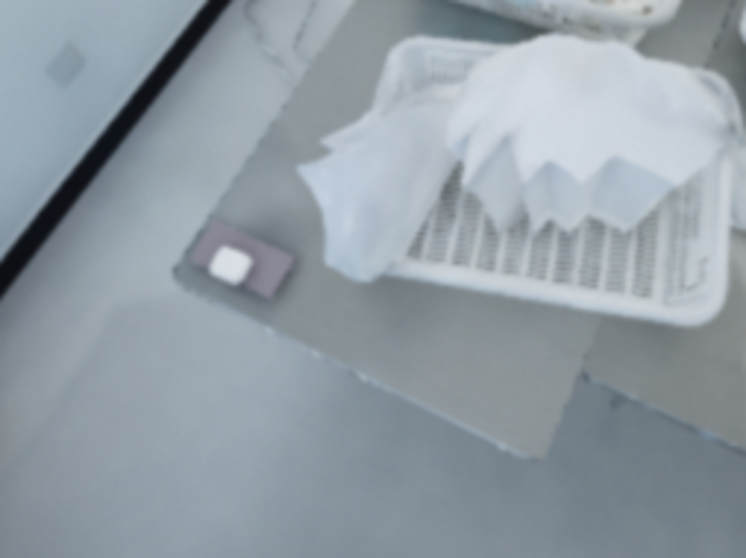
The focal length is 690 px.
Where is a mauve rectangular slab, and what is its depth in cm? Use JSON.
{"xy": [259, 283], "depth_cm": 100.5}
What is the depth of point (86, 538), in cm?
159.4
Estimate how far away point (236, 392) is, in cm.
170.9
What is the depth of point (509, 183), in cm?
93.7
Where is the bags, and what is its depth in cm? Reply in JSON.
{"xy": [527, 136], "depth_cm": 86.3}
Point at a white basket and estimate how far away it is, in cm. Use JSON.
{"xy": [715, 277], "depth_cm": 82.5}
